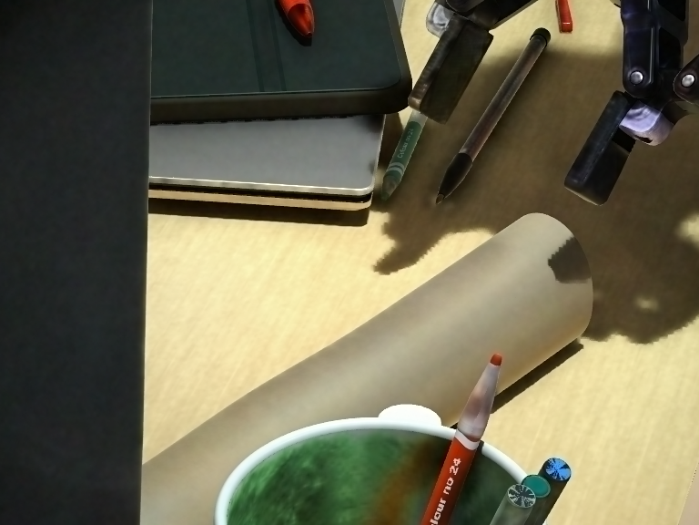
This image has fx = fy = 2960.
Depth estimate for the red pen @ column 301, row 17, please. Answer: Seen from the camera, the red pen @ column 301, row 17 lies at a depth of 47.6 inches.
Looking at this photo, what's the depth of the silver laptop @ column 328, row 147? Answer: The camera sees the silver laptop @ column 328, row 147 at a depth of 45.9 inches.
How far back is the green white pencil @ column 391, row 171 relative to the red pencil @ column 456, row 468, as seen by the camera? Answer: Along the optical axis, the green white pencil @ column 391, row 171 is offset behind the red pencil @ column 456, row 468 by 15.6 inches.
